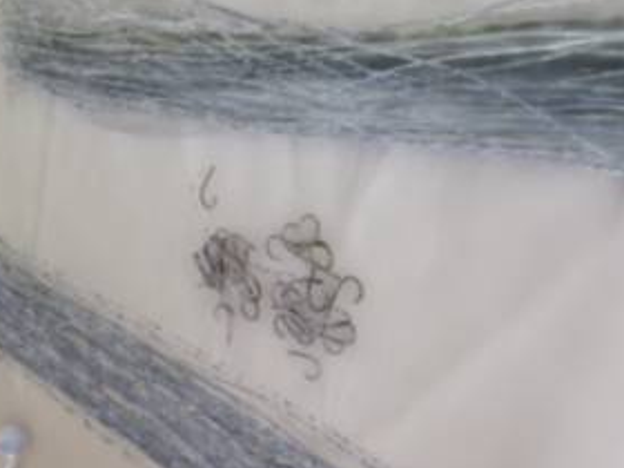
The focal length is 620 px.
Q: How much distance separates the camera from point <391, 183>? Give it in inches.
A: That's 7.2 inches.
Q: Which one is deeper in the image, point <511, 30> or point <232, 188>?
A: The more distant is point <232, 188>.
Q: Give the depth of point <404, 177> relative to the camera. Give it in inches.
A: It's roughly 7.1 inches from the lens.
